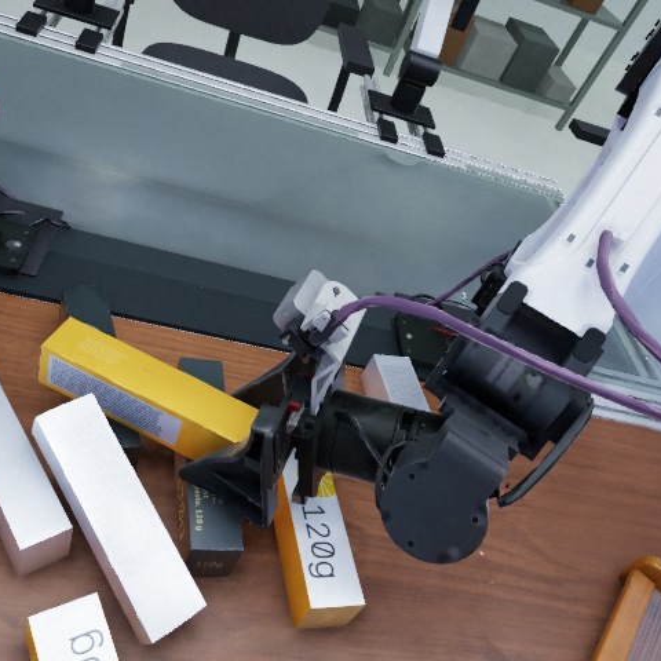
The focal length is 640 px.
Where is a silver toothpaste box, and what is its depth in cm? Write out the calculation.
Location: (84, 433)
Opposite edges: (60, 404), (175, 627)
Apparent span = sqrt((175 - 60)^2 + (627 - 404)^2) = 251 px
True span ≈ 16.7 cm
Distance from the camera = focal length * true span / apparent span = 640 * 16.7 / 251 = 42.6 cm
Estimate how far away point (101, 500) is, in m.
0.431
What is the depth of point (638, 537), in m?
0.644
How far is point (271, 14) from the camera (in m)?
1.782
